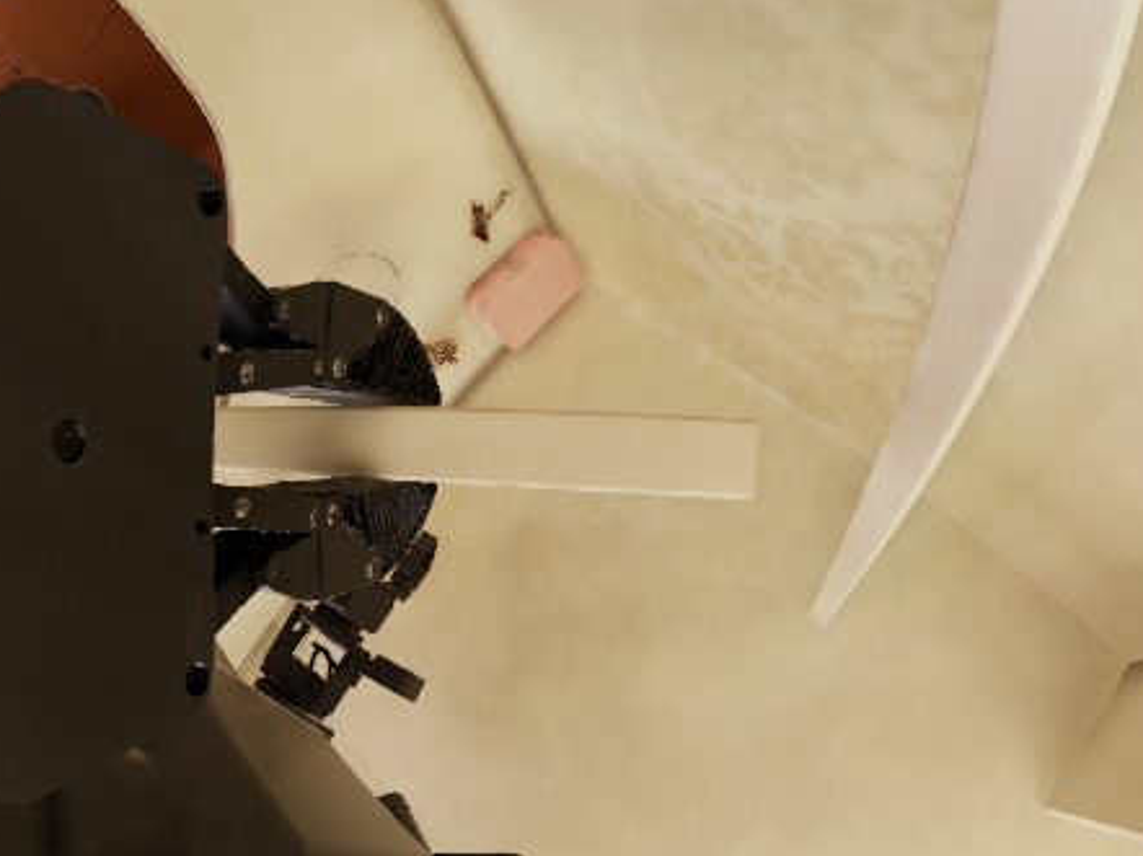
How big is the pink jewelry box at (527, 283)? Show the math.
Actual size ≈ 16.4 cm
Edge pixels: (483, 328), (566, 245)
Size in pixels = √((566 - 483)² + (328 - 245)²) = 117 px
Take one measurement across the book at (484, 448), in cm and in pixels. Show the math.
Actual size ≈ 1.9 cm
Edge pixels: (483, 483), (487, 409)
Size in pixels = √((487 - 483)² + (483 - 409)²) = 74 px
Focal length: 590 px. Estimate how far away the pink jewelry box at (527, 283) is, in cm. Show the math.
Depth = focal length · actual size / size in pixels = 590 · 16.4 / 117 = 82.7 cm
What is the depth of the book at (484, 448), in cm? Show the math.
Depth = focal length · actual size / size in pixels = 590 · 1.9 / 74 = 15.1 cm
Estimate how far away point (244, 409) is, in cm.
15.7
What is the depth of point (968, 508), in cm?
56.9
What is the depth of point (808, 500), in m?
0.672
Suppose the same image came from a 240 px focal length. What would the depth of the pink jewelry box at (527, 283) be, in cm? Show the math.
Depth = focal length · actual size / size in pixels = 240 · 16.4 / 117 = 33.6 cm
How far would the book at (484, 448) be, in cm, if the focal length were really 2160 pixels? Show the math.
Depth = focal length · actual size / size in pixels = 2160 · 1.9 / 74 = 55.5 cm
